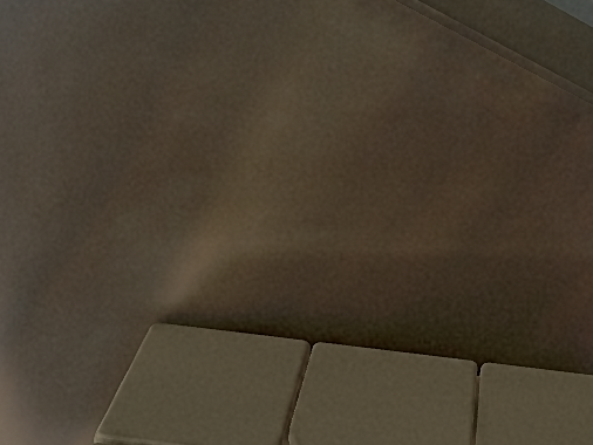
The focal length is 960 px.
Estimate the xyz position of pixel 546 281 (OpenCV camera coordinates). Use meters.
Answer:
(0.027, 0.006, 0.102)

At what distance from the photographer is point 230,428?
3.66 inches

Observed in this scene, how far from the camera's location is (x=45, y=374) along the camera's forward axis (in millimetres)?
113

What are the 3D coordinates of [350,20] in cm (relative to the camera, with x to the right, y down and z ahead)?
(0.5, -1.8, 8.7)

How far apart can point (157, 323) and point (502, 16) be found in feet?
0.161

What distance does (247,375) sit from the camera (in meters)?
0.099

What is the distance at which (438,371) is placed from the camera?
99 mm

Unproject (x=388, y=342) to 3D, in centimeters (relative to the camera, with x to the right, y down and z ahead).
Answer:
(1.0, 1.4, 10.8)

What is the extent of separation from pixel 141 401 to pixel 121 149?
2.5 centimetres

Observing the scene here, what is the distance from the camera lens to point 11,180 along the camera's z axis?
0.099 metres

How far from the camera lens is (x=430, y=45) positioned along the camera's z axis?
8.8 cm

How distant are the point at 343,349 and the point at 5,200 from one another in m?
0.038

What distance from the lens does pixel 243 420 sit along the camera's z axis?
3.69 inches

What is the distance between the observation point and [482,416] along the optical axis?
0.094m

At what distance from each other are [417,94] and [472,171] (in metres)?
0.010

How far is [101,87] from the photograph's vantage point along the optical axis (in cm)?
9.2
